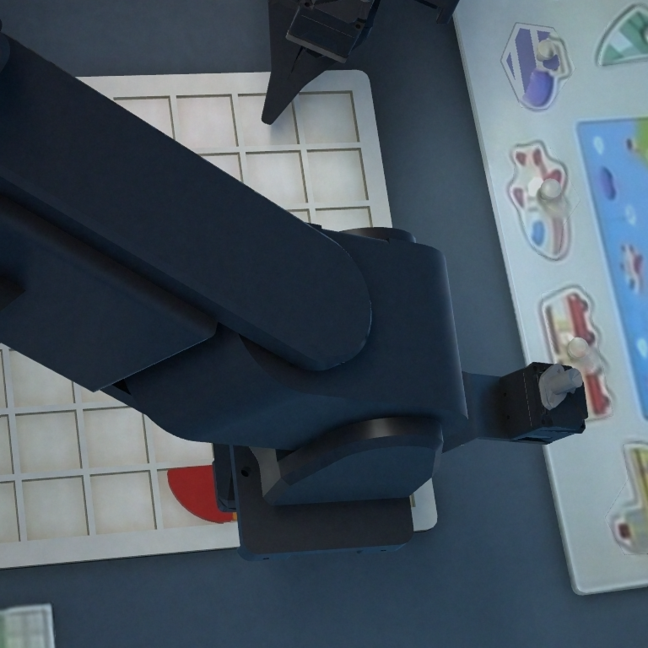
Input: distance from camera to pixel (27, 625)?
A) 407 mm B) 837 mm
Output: B)
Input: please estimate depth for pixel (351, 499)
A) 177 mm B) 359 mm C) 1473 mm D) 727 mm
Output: D)
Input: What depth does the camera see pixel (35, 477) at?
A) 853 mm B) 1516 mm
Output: A)
